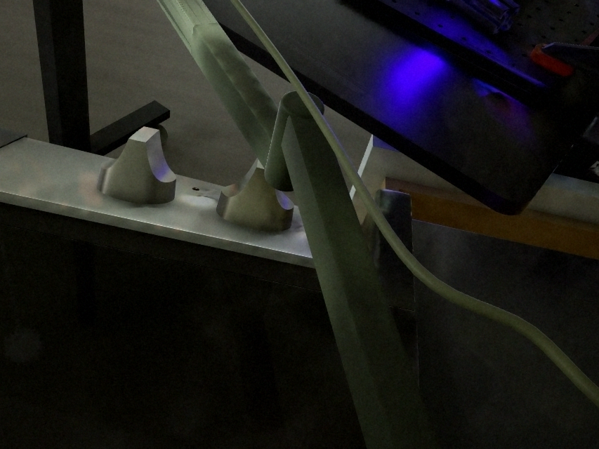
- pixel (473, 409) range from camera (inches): 13.2
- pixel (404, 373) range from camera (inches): 8.6
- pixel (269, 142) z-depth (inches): 12.9
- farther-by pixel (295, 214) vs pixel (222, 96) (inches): 2.7
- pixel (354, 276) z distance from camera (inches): 9.5
